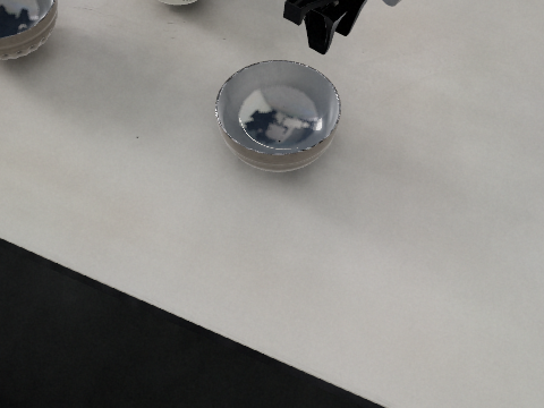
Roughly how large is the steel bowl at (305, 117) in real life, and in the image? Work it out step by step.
Actual size ~ 14.0 cm
Edge pixels: (216, 116), (340, 116)
Apparent size = 340 - 216 = 124 px
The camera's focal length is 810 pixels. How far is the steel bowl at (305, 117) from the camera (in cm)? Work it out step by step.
Distance = focal length * actual size / apparent size = 810 * 14.0 / 124 = 91.5 cm
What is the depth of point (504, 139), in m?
0.96
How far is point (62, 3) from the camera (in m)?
1.09
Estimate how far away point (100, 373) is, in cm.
158.6
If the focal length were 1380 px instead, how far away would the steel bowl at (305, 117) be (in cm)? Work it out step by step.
Distance = focal length * actual size / apparent size = 1380 * 14.0 / 124 = 155.8 cm
